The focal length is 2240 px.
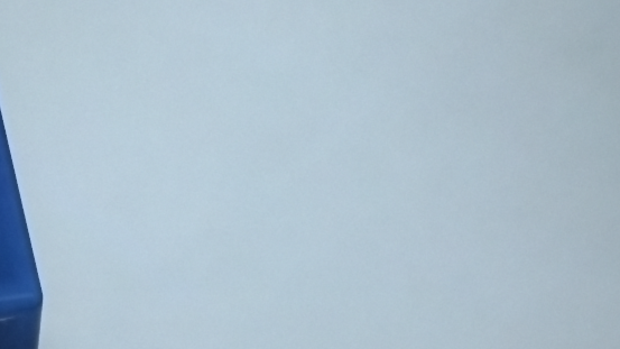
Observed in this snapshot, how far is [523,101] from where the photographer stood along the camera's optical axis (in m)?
0.440

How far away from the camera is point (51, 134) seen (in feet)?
1.374

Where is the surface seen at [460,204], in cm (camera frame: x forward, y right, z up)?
(42.4, 2.8, -0.6)

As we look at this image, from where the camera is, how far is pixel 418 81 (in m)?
0.439

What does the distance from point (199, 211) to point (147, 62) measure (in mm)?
36

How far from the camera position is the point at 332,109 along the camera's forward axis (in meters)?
0.432

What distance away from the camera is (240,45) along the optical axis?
0.438 metres

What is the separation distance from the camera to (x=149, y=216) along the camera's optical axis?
412mm

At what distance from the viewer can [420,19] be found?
448 millimetres

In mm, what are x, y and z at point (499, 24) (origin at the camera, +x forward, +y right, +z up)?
(451, 38, 30)

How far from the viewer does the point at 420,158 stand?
42.9 cm

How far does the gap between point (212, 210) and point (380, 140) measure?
0.037m

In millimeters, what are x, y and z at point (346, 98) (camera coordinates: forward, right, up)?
(434, 7, 15)

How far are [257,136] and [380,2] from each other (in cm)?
4.3

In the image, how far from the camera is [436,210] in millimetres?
422

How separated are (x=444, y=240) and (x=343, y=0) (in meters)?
0.059

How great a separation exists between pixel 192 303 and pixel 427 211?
50mm
